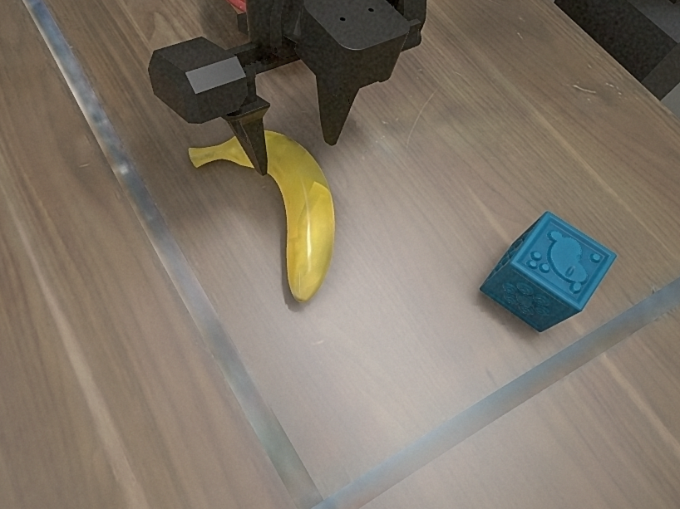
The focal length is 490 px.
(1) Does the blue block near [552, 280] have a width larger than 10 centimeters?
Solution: no
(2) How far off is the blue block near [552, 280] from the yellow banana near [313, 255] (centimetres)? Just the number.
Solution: 16.3
